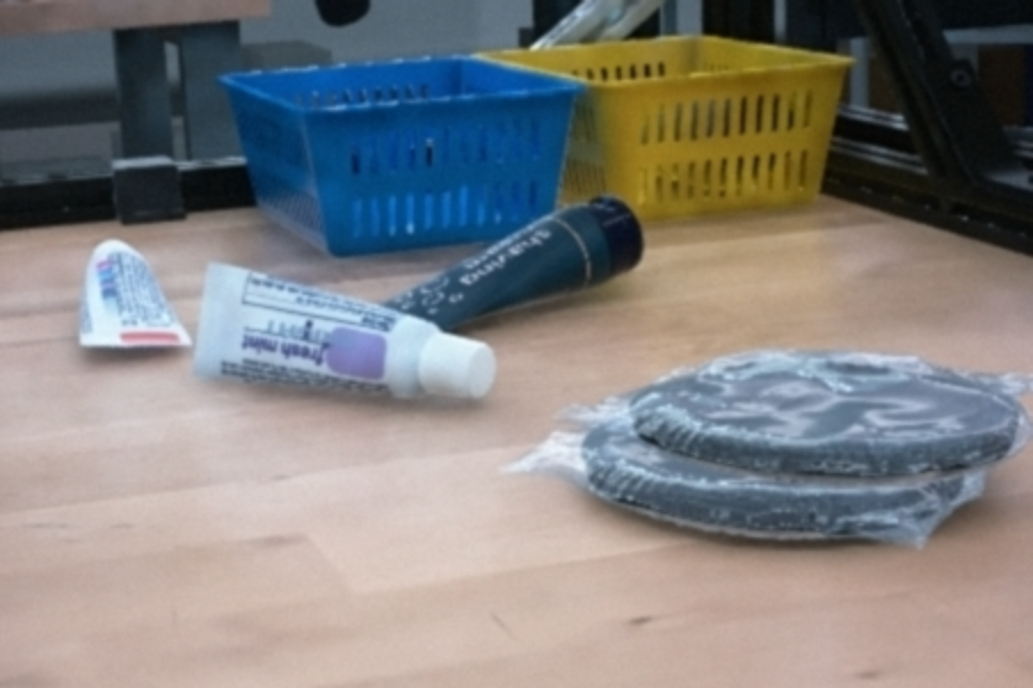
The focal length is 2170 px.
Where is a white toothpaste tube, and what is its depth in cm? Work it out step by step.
Position in the image: (229, 341)
Edge pixels: (310, 385), (324, 292)
Size in the image = sqrt((324 - 310)^2 + (385 - 292)^2) = 94 px
Actual size ≈ 2.7 cm
Depth = focal length * actual size / size in the image = 2170 * 2.7 / 94 = 62.3 cm
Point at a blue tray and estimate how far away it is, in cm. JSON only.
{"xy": [476, 179], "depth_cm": 81.8}
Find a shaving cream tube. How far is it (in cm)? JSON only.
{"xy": [449, 300], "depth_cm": 69.5}
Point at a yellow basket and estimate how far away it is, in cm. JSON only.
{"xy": [615, 113], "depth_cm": 83.0}
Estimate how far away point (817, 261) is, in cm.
77.2
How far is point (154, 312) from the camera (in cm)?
69.8
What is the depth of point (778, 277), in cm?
74.8
